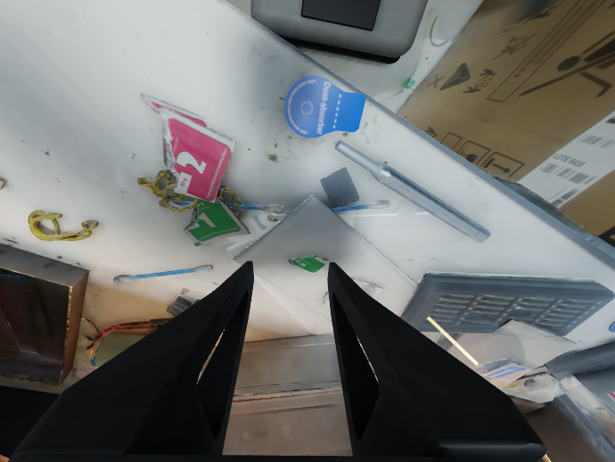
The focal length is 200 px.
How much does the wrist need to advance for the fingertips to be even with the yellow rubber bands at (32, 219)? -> ~31mm
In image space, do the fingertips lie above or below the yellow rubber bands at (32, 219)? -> below
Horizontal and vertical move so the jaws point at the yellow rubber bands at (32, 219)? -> left 171mm, then up 14mm
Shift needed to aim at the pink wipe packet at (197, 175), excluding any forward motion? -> left 53mm, then up 46mm
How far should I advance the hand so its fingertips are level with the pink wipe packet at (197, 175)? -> ~26mm
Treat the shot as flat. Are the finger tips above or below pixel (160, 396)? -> above
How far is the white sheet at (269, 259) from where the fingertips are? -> ~50mm
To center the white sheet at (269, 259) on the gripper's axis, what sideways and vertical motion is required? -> left 17mm, then down 26mm
